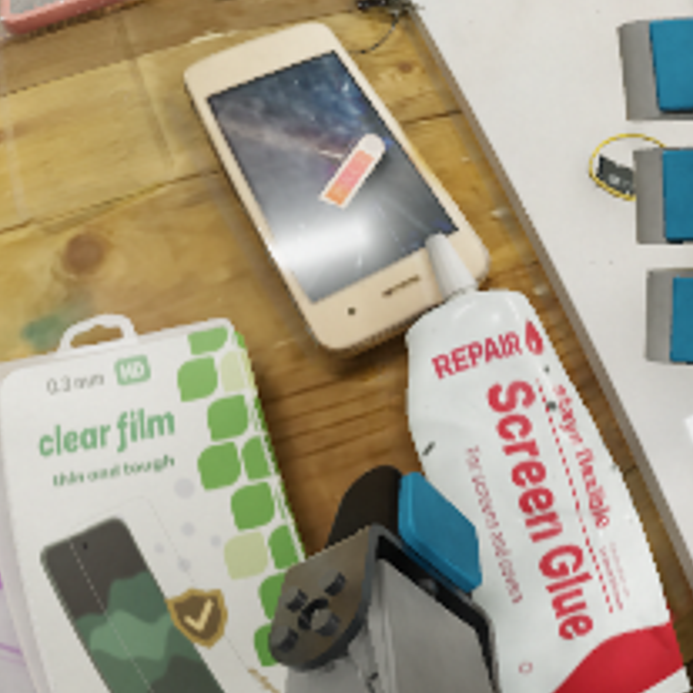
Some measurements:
| the point at x=229, y=550 distance from the white glue tube at x=554, y=644 (mm) | 97 |
| nearest to cam (the white glue tube at x=554, y=644|the point at x=436, y=51) | white glue tube at x=554, y=644 |
| the point at x=323, y=192 depth value (mm) | 202 |
